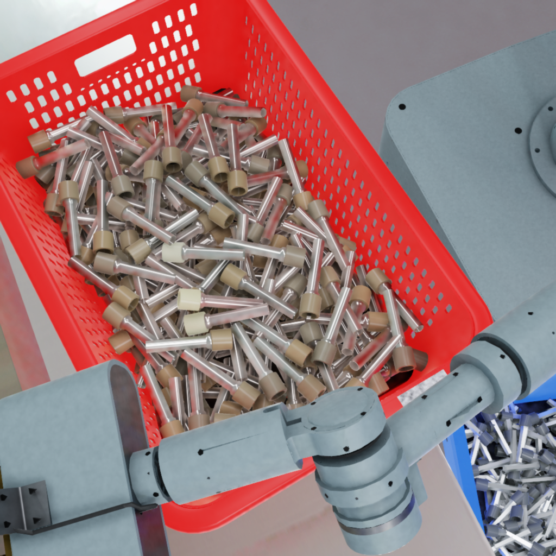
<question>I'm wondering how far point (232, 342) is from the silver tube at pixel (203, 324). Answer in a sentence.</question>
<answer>Between the silver tube at pixel (203, 324) and point (232, 342), the distance is 3.4 centimetres.</answer>
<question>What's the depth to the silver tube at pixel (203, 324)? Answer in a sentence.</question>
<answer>The range from the camera to the silver tube at pixel (203, 324) is 82.2 centimetres.</answer>
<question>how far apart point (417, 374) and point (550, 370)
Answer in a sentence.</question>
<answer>A string stretched from point (417, 374) to point (550, 370) would measure 32.7 centimetres.</answer>
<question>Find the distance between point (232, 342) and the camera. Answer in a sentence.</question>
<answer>The photo places point (232, 342) at a depth of 81.9 centimetres.</answer>
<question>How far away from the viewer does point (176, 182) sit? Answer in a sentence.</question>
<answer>Point (176, 182) is at a depth of 89.1 centimetres.</answer>
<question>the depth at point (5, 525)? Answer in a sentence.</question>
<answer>In this image, the depth of point (5, 525) is roughly 48.2 centimetres.</answer>
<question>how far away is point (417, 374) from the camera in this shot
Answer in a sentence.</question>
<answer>From the viewpoint of this photo, point (417, 374) is 87.1 centimetres away.</answer>
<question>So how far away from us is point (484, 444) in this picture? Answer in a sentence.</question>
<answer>The photo places point (484, 444) at a depth of 145.4 centimetres.</answer>
